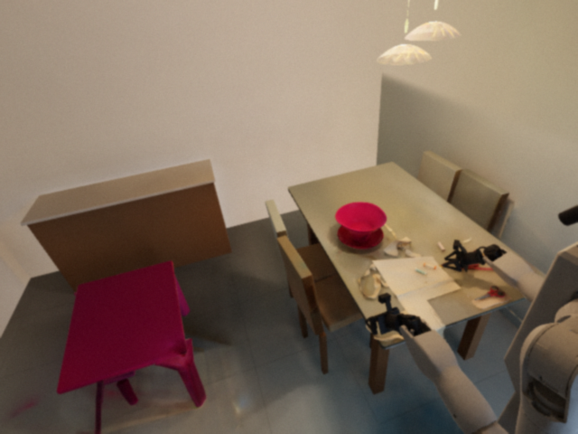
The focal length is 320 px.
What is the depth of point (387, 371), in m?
2.04
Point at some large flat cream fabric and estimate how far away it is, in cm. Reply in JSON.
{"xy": [429, 286], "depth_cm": 154.1}
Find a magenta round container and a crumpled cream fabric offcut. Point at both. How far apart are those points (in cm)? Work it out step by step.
Magenta round container: pixel (355, 227), depth ≈ 186.4 cm
Crumpled cream fabric offcut: pixel (394, 251), depth ≈ 173.7 cm
Difference in the image plane ≈ 22.1 cm
Depth difference = 186.4 - 173.7 = 12.7 cm
Distance = √(difference in the image plane² + depth difference²) = √(22.1² + 12.7²) = 25.5 cm
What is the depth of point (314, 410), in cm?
190.3
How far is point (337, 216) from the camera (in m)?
1.82
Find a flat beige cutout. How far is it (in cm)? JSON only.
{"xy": [490, 300], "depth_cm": 144.0}
